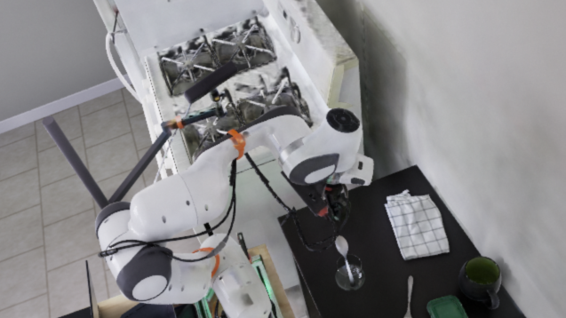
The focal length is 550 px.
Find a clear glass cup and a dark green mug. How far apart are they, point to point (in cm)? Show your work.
Clear glass cup: at (348, 283), depth ≈ 158.4 cm
Dark green mug: at (476, 276), depth ≈ 157.6 cm
Gap in the image plane ≈ 36.3 cm
Depth gap = 158.4 - 157.6 = 0.8 cm
Straight-line distance = √(gap in the image plane² + depth gap²) = √(36.3² + 0.8²) = 36.3 cm
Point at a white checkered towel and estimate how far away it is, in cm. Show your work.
Location: (414, 227)
Opposite edges: (394, 231), (441, 216)
Apparent size = √((441 - 394)² + (231 - 216)²) = 49 px
True size ≈ 15.2 cm
Depth = focal length × true size / apparent size = 550 × 15.2 / 49 = 170.6 cm
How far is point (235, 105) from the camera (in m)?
2.005
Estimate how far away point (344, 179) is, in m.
1.209
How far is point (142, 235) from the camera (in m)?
1.034
